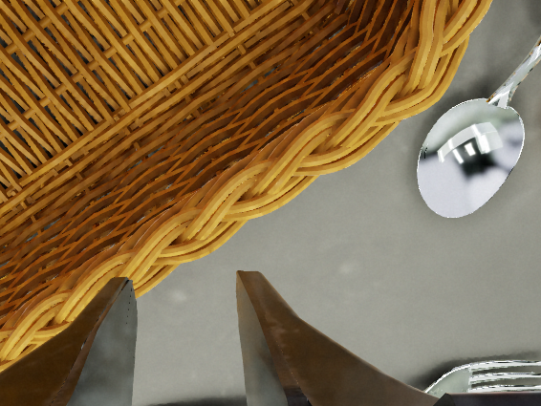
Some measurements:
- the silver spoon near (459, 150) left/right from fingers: 9.8 cm right.
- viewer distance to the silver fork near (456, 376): 28.0 cm.
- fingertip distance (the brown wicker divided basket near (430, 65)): 7.8 cm.
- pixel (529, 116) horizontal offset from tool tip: 12.2 cm right.
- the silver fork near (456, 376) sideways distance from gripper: 11.3 cm right.
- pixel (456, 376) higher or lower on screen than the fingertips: Lower.
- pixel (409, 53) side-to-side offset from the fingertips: 5.7 cm right.
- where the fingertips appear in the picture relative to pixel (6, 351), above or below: Above.
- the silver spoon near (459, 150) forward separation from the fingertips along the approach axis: 8.2 cm.
